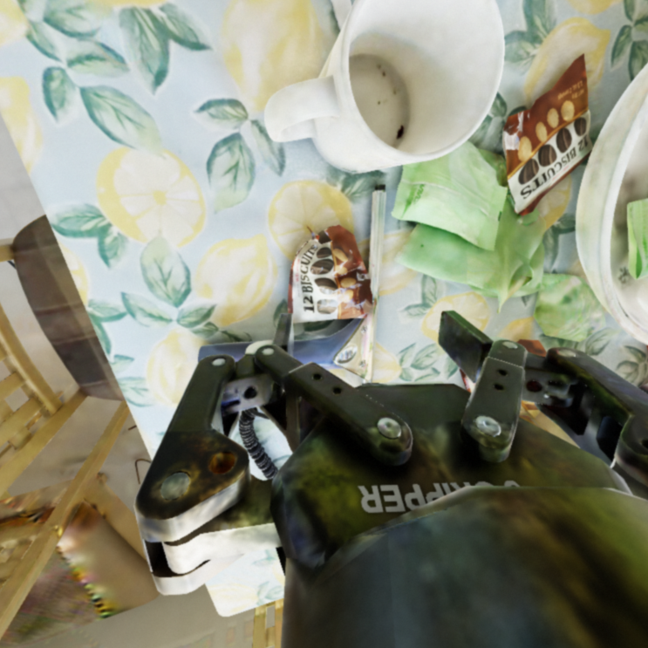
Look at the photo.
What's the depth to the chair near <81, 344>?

The depth is 0.523 metres.

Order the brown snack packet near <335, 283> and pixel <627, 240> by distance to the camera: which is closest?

The brown snack packet near <335, 283> sits closer.

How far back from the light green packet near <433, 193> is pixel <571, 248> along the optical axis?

Pixel <571, 248> is 0.087 metres farther back.

